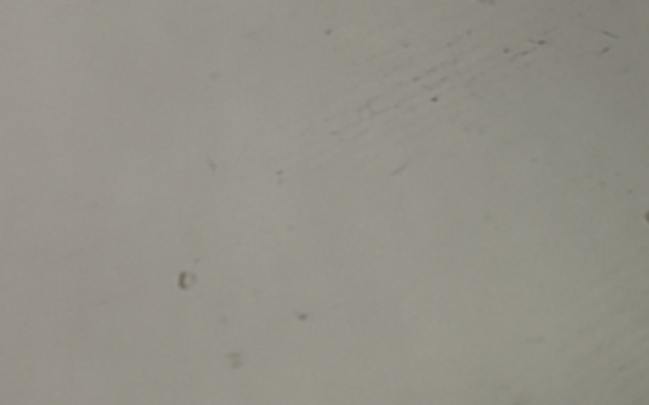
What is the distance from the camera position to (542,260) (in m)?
0.306

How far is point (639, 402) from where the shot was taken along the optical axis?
29.5cm

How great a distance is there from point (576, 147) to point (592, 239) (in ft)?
0.072

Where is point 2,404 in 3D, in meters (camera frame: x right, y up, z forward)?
(-0.061, -0.038, 0.271)

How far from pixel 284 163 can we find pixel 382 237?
0.026m

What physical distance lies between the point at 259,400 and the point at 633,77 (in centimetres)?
11.7

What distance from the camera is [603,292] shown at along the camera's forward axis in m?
0.305

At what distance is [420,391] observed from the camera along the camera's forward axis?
0.288 metres

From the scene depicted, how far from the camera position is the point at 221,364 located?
0.927ft

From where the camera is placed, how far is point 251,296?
291 mm

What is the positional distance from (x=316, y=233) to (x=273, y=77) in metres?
0.038

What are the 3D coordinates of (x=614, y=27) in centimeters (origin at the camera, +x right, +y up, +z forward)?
(6.6, 4.0, 33.8)

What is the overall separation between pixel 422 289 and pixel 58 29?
9.6 cm

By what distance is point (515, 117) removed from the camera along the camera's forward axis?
0.322 m

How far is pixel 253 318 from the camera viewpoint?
0.288 meters

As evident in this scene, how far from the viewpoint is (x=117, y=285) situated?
0.286 metres

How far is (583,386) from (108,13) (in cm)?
12.7

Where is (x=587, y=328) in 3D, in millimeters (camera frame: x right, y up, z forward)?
(53, -25, 301)
